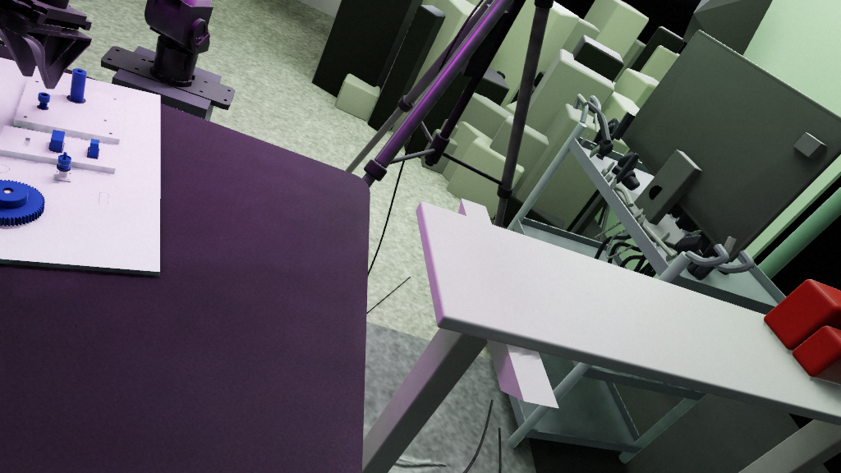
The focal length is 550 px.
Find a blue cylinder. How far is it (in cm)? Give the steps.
Pixel: (76, 94)
Edges: (76, 102), (80, 69)
Size in the image = sqrt((80 - 76)**2 + (102 - 69)**2) = 33 px
Real size ~ 4.4 cm
Depth = focal length * real size / size in the image = 550 * 4.4 / 33 = 73.3 cm
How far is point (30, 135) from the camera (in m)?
0.636
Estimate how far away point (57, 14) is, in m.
0.578
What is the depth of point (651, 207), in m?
1.483
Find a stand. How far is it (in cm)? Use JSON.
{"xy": [485, 21], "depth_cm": 100.1}
